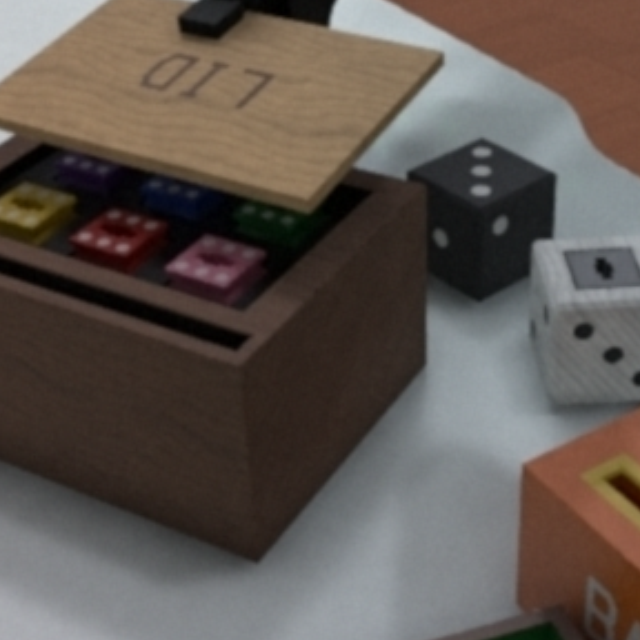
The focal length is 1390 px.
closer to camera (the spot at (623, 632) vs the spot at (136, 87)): The spot at (623, 632).
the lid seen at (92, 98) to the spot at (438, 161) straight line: 16 cm.
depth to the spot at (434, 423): 54 cm.
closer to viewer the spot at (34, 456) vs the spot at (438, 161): The spot at (34, 456).
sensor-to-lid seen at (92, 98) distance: 51 cm.
